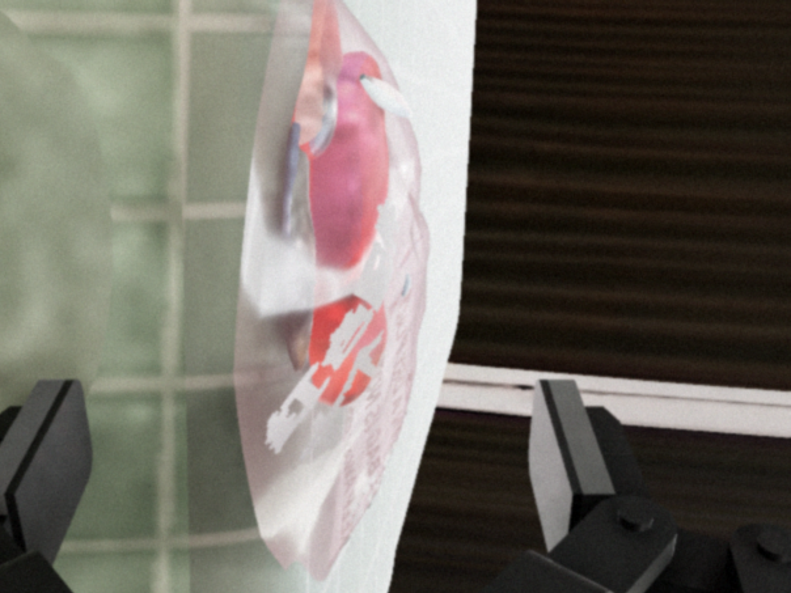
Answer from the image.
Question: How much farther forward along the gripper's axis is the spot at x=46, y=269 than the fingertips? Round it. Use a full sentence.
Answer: Along the tool axis, the spot at x=46, y=269 sits beyond the tool tip by 2 centimetres.

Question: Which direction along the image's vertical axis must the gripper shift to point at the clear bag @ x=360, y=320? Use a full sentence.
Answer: In the camera picture, the jaws need to travel toward the clear bag @ x=360, y=320 by going up.

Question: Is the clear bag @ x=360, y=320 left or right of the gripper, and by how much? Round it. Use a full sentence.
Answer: The side-to-side move that centers the gripper on the clear bag @ x=360, y=320 is 1 centimetre to the right.

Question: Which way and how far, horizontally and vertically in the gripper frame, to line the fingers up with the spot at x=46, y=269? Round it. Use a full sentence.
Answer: To center the spot at x=46, y=269 on the tool axis, the gripper moves 6 centimetres to the left and 2 centimetres up.

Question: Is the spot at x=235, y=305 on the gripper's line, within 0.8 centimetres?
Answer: Nope.

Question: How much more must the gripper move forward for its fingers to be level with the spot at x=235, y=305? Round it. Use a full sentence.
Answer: Looking down the gripper's axis, the fingertips are behind the spot at x=235, y=305 by 3 centimetres.

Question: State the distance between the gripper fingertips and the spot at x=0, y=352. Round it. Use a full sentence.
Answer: Measured from the fingertips, the spot at x=0, y=352 is 7 centimetres away.

